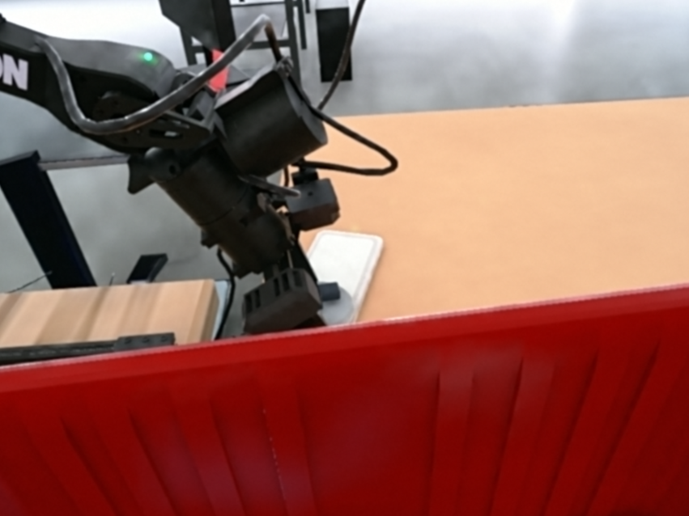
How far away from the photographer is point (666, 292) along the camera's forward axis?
0.261 m

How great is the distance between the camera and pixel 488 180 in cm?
75.5

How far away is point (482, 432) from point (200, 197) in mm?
251

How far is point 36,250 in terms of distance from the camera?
3.776 ft

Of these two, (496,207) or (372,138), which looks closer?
(496,207)

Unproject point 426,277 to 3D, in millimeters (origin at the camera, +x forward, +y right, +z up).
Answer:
(592, 92, -22)

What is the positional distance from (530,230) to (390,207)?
18.2cm

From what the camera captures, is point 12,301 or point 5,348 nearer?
point 5,348

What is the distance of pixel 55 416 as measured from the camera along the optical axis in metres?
0.242

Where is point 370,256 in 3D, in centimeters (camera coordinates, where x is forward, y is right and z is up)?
(61.1, 3.0, 0.1)

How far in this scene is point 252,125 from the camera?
35.9 centimetres

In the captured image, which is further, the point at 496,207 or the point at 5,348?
the point at 496,207

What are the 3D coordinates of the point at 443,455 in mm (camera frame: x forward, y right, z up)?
(296, 56, -112)

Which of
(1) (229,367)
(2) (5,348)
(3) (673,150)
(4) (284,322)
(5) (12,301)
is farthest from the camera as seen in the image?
(3) (673,150)

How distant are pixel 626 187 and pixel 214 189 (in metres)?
0.589

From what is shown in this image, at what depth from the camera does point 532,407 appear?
27.8 cm

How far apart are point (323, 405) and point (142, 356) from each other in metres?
0.091

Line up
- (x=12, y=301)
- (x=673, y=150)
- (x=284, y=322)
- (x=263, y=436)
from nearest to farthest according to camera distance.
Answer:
(x=263, y=436), (x=284, y=322), (x=12, y=301), (x=673, y=150)

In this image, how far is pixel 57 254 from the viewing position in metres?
1.165

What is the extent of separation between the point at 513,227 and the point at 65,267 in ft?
3.307

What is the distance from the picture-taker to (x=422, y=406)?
0.890 ft

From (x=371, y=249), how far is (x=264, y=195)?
0.544 feet

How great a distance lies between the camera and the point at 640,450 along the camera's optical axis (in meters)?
0.324
